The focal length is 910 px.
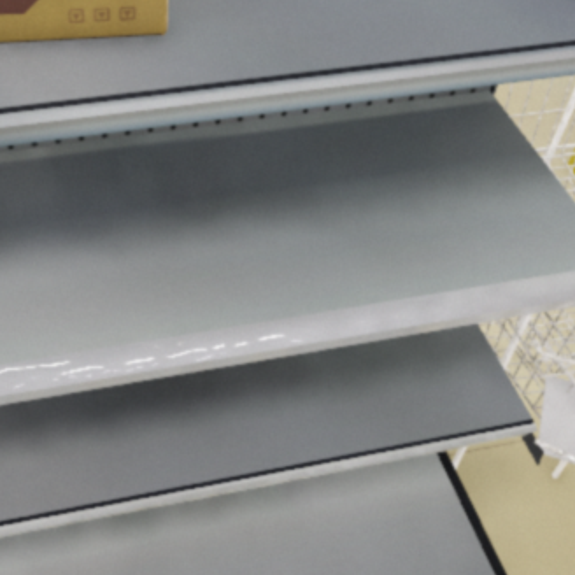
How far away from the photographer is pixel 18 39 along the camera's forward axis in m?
0.58

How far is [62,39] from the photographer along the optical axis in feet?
1.93

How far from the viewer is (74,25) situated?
581 millimetres

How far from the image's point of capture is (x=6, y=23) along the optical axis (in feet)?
1.86

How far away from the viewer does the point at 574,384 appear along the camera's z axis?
1.17 meters

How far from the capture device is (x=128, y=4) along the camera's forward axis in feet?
1.90
